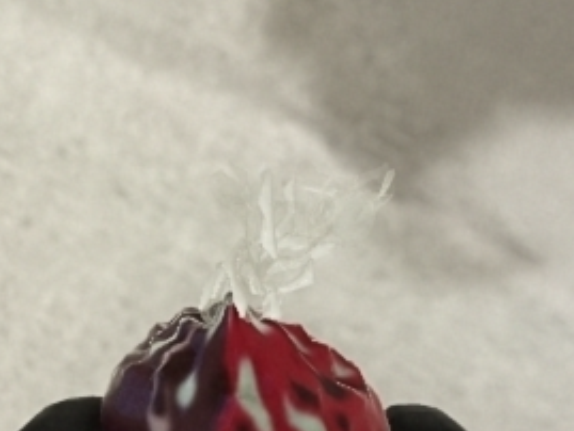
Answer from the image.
From the lens, point (566, 131) is about 11.8 centimetres away.
The depth at point (261, 423) is 7.4 centimetres.
Point (308, 389) and point (261, 423) are 0.4 centimetres apart.
Of the two, point (449, 56) and point (101, 333), the farther is point (101, 333).
From the lens, point (308, 389) is about 7.5 centimetres away.
